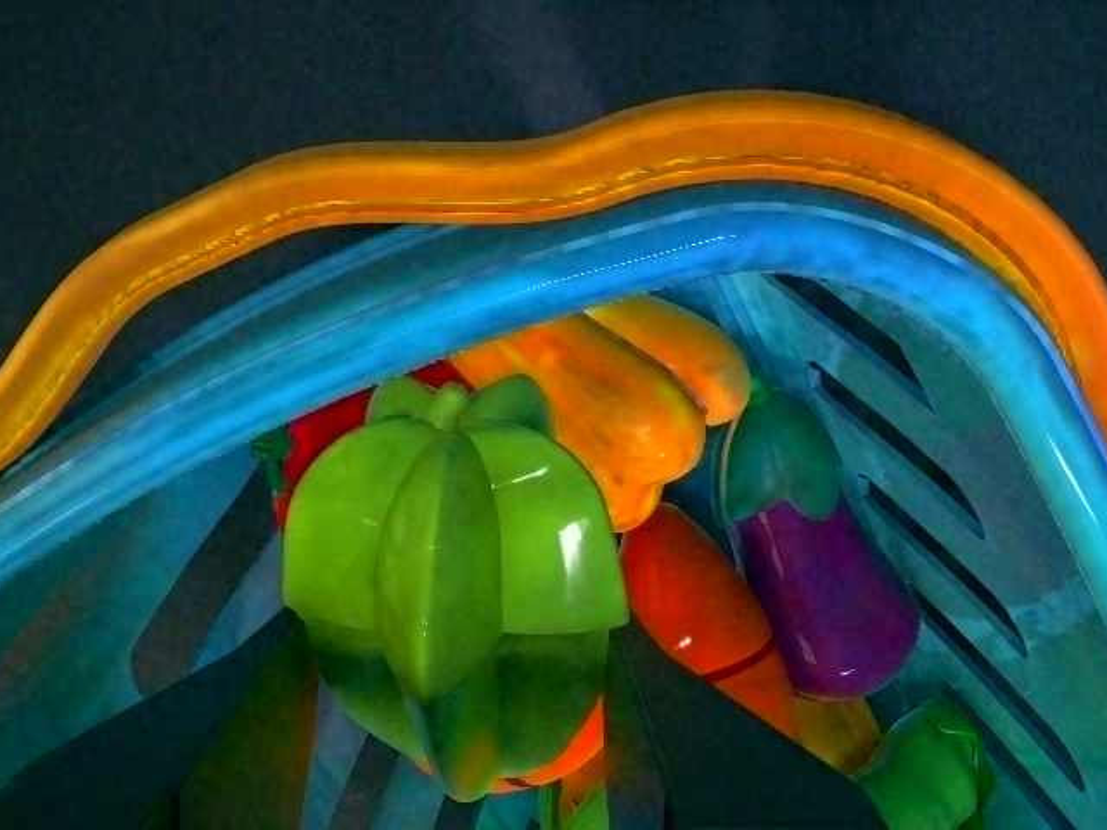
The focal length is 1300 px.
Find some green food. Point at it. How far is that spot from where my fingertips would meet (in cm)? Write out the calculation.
Where the fingertips would meet: at (468, 627), depth ≈ 20.8 cm
Green food: at (390, 547), depth ≈ 17.0 cm
Forward = object depth - fingertip depth = 17.0 - 20.8 = -3.8 cm
Right of the fingertips ≈ -0.8 cm
Down from the fingertips ≈ -1.7 cm
Straight-line distance = sqrt(forward^2 + right^2 + down^2) = sqrt((-3.8)^2 + (-0.8)^2 + (-1.7)^2) = 4.2 cm
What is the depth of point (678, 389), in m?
0.26
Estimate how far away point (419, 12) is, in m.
0.27
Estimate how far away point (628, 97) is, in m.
0.28
